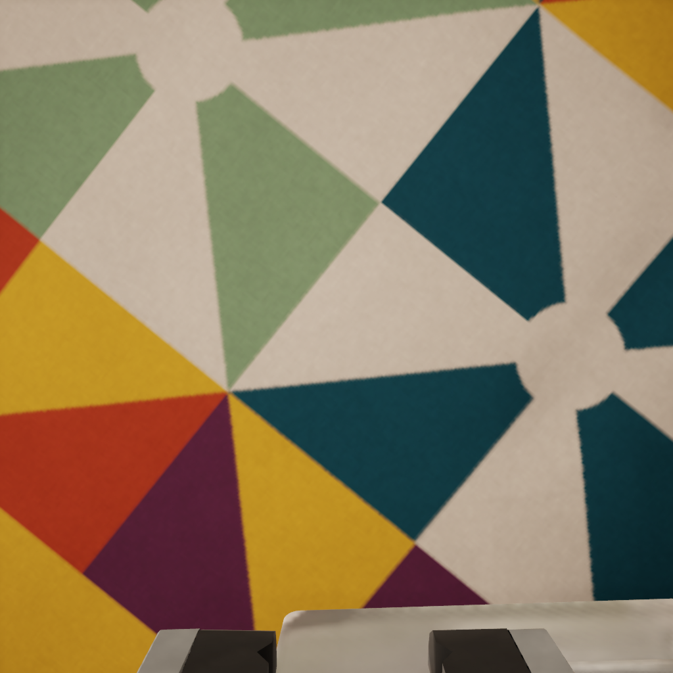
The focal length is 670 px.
What's the length of the vector from the surface at (x=4, y=661) to the surface at (x=91, y=412)?
A: 7 centimeters
B: 5 centimeters
C: 3 centimeters
D: 11 centimeters
Answer: D
Could you estimate how far the surface at (x=154, y=84) is from the camera?
A: 26 centimeters
B: 13 centimeters
Answer: A
Q: distance between the surface at (x=154, y=84) and the surface at (x=376, y=303)?
A: 12 centimeters
B: 6 centimeters
C: 25 centimeters
Answer: A
Taking 53 centimeters as the threshold, is the surface at (x=227, y=558) beyond it from the camera?
A: No
B: Yes
Answer: A
